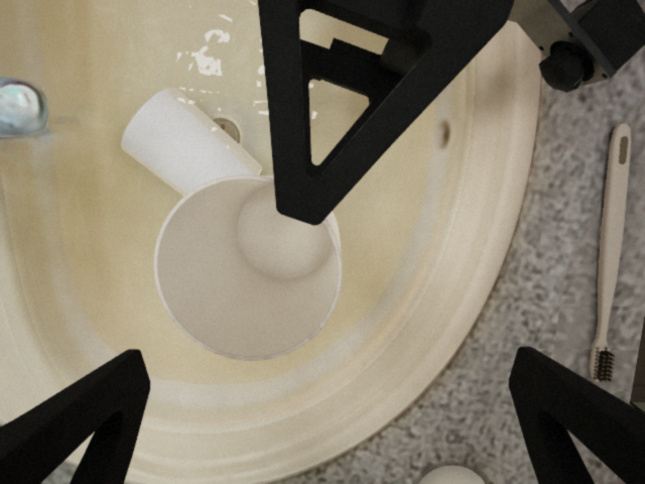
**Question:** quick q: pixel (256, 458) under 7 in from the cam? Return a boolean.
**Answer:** false

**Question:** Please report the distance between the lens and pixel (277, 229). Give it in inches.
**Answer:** Roughly 8.9 in from the viewpoint.

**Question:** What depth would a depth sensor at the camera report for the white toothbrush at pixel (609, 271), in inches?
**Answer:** It's about 11.1 in away.

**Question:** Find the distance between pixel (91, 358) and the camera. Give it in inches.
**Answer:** 12.9 in or so.

